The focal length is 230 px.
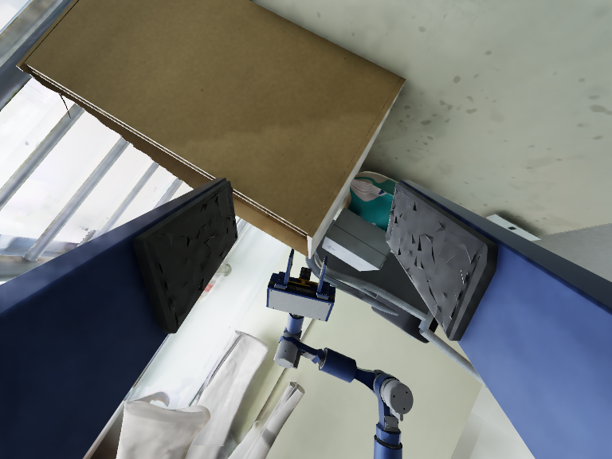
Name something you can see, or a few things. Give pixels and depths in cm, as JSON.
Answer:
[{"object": "brown cardboard box", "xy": [221, 91], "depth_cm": 12.7}, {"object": "small carton", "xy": [360, 248], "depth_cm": 20.7}]

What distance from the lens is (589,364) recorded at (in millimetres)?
28

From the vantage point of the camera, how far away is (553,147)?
11.8 cm

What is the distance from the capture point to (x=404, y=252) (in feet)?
0.253

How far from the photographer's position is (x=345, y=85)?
12.7 centimetres

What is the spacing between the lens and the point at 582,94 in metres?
0.094

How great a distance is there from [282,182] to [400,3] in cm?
9.5

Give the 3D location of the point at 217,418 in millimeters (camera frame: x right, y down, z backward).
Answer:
(-418, 889, -1058)

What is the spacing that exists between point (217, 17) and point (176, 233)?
15.5 centimetres

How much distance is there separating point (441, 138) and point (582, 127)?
0.201 feet

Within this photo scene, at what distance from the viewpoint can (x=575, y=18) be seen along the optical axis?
77 millimetres

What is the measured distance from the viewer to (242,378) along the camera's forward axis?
1081 millimetres

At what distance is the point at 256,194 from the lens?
0.117 m

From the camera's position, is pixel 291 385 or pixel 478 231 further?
pixel 291 385

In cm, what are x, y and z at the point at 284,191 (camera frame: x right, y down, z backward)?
(-1.1, -2.0, -11.7)

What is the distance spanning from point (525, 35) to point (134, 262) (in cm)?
15.0

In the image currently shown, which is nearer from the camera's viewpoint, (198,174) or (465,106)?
(465,106)

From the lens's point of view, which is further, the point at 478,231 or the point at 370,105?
the point at 370,105
